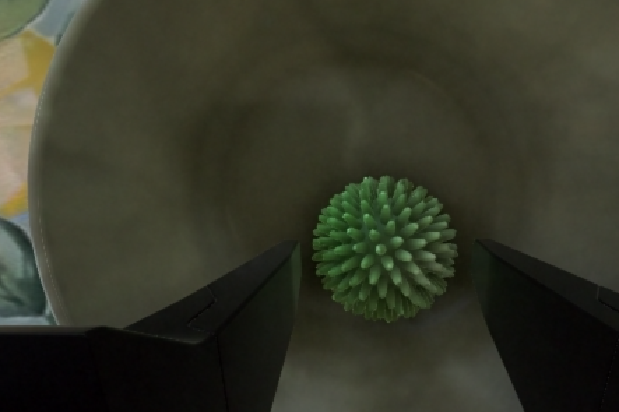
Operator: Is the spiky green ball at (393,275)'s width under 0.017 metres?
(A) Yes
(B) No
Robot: B
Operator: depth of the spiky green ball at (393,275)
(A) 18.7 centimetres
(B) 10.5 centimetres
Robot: B
